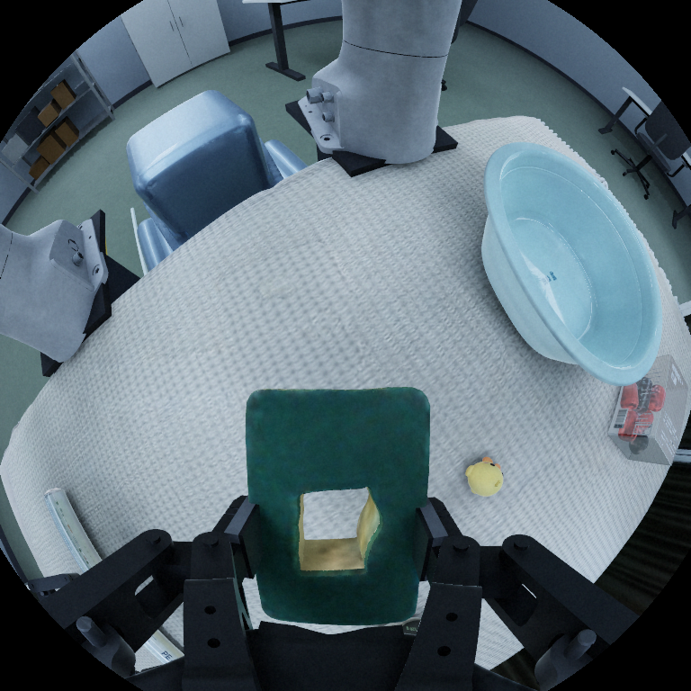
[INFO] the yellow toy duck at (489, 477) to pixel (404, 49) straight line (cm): 37.9
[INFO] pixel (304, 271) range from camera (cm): 25.5
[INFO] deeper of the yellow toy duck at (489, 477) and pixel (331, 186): pixel (331, 186)
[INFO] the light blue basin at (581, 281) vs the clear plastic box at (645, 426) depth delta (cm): 9.3
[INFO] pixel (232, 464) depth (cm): 22.0
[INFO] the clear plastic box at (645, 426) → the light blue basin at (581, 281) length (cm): 19.6
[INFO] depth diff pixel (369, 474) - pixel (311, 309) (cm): -15.8
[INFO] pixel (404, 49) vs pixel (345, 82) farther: pixel (345, 82)
